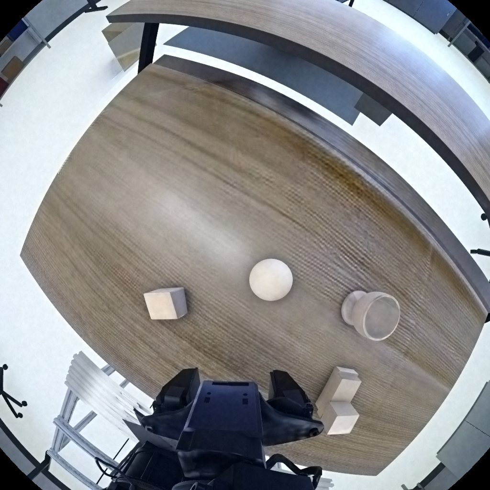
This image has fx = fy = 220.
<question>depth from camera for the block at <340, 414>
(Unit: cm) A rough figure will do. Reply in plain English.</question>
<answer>From the lens, the block at <340, 414> is about 17 cm away.</answer>
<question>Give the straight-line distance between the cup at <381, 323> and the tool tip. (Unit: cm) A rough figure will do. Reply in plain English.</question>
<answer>The cup at <381, 323> sits 16 cm from the gripper's fingertips.</answer>
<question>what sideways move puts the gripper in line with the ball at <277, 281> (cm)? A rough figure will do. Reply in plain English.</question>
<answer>The side offset from the fingertips to the ball at <277, 281> works out to 4 cm to the right.</answer>
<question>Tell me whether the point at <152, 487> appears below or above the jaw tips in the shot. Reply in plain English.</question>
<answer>The point at <152, 487> appears below the jaw tips in the shot.</answer>
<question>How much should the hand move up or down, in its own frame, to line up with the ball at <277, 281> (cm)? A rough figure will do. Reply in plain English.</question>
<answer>In the end effector frame, the vertical misalignment between the approach axis and the ball at <277, 281> is 8 cm up.</answer>
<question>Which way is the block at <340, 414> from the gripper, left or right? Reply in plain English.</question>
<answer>Relative to my fingers, the block at <340, 414> is on my right.</answer>
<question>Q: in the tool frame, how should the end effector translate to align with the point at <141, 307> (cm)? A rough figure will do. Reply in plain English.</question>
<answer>To aim the arm at the point at <141, 307>, jog it 11 cm to the left and 4 cm up.</answer>
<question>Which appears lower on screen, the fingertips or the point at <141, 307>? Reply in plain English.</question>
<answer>The fingertips are lower in the image.</answer>
